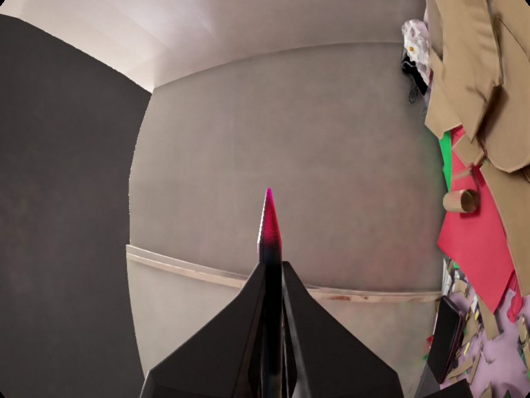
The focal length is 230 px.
Current distance from fingertips to the black phone seen at (440, 349)? Tell me briefly. Answer: The gap is 42.0 cm.
Looking at the image, is the tapered cardboard scrap seen at (474, 326) situated on the gripper's left or right? Tell me briefly. Answer: Right, as far as I can tell.
Estimate the distance between the camera and the tapered cardboard scrap seen at (474, 326). Tell me briefly. Answer: I'd estimate 18.7 cm.
